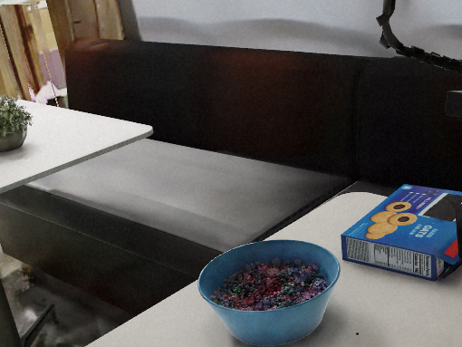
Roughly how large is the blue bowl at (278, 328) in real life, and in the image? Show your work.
Actual span: about 16.0 cm
Opposite edges: (200, 292), (332, 292)
Span in the image = 332 - 200 = 132 px
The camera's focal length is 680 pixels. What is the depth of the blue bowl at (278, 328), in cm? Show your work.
Depth = focal length * actual span / span in the image = 680 * 16.0 / 132 = 82.4 cm
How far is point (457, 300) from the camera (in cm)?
85.6
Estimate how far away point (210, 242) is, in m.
1.659
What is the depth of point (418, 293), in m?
0.882
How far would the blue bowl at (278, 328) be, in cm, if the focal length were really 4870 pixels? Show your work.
Depth = focal length * actual span / span in the image = 4870 * 16.0 / 132 = 590.3 cm
